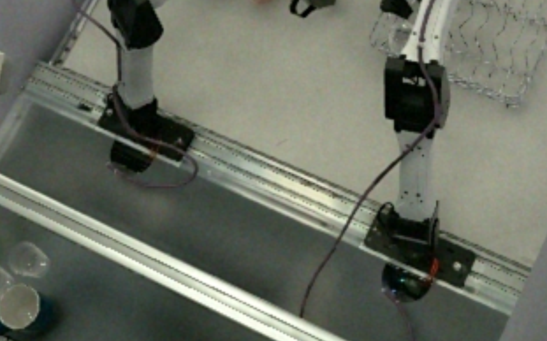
Camera distance of pixel column 428, row 185? -> Approximately 5.9ft.
Camera distance of pixel column 335, row 14? -> Approximately 7.1ft.
Camera distance of pixel column 359, row 14? -> Approximately 7.1ft.
Camera distance of the tumbler at column 27, row 261? -> Approximately 7.0ft.
Camera distance of the blue mug at column 27, row 308? -> Approximately 7.0ft.
Camera distance of pixel column 148, row 129? -> Approximately 7.0ft.
